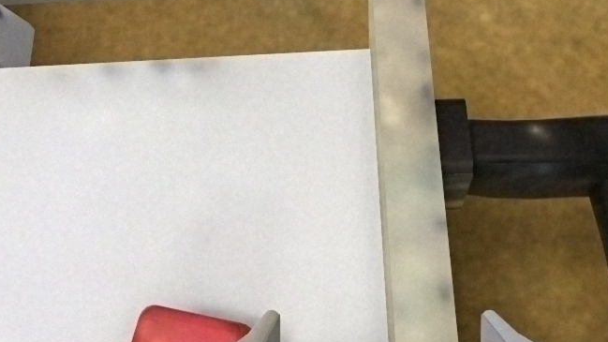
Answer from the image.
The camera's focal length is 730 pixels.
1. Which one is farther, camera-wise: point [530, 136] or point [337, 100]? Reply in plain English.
Point [337, 100], I'd say.
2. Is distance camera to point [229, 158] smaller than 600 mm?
Yep
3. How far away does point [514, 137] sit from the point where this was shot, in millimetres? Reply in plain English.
Close to 221 mm.
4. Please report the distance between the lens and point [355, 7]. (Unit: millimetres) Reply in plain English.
Roughly 421 mm from the viewpoint.
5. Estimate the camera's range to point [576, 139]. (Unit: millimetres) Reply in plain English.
Its depth is about 219 mm.
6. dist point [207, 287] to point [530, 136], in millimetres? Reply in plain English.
Around 127 mm, point to point.
